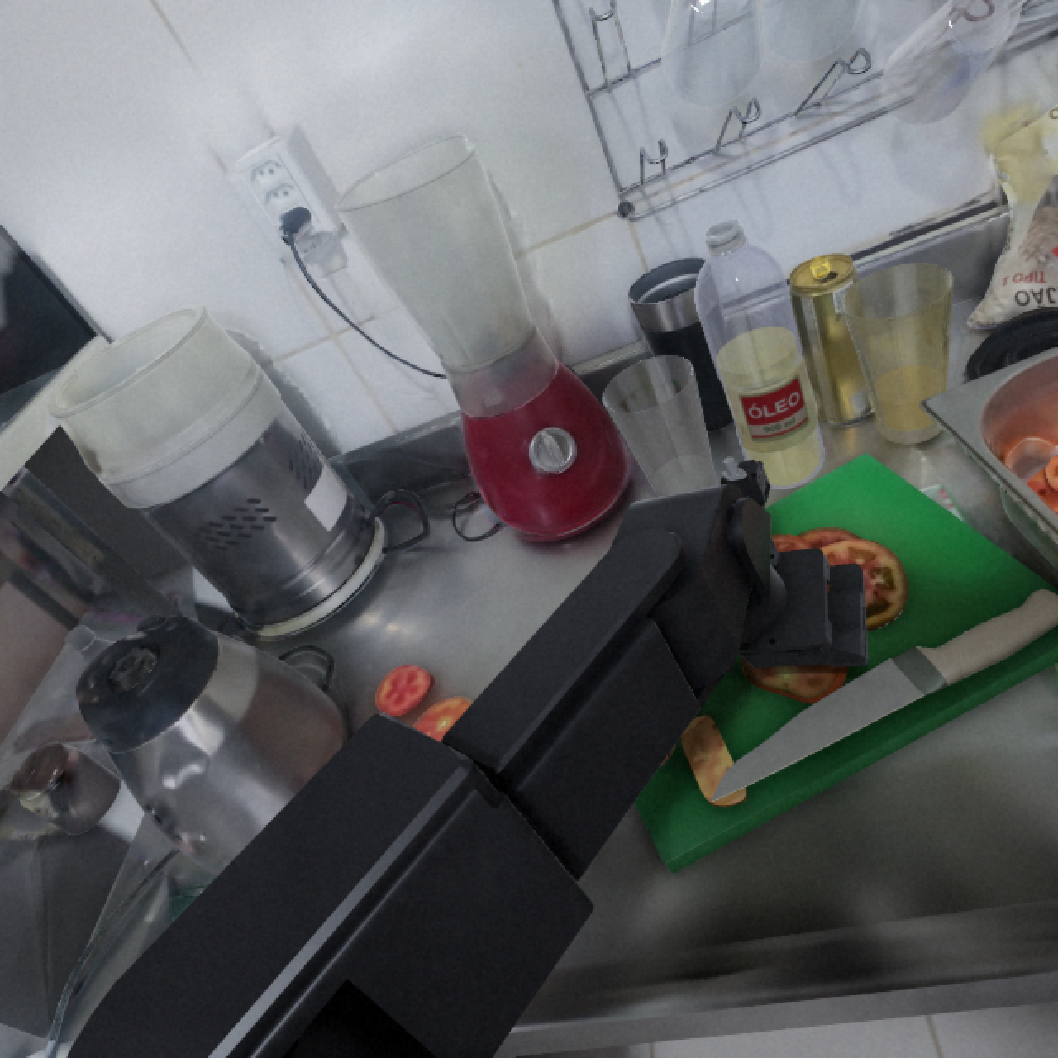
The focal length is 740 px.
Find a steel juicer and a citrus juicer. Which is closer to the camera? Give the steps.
Steel juicer: at (286, 561), depth ~ 81.5 cm
Citrus juicer: at (182, 422), depth ~ 70.5 cm
Compare the depths: 70.5 < 81.5
Answer: citrus juicer
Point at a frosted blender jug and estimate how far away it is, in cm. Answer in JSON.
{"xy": [450, 245], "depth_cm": 62.3}
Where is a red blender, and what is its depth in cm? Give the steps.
Pixel: (533, 488)
Edges: (521, 406), (581, 525)
Span in pixels = sqrt((581 - 521)**2 + (525 - 406)**2) = 133 px
Physical span ~ 13.8 cm
Distance = focal length * physical span / span in pixels = 740 * 13.8 / 133 = 76.8 cm
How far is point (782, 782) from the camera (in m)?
0.495
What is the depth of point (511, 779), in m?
0.298
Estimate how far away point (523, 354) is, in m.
0.719
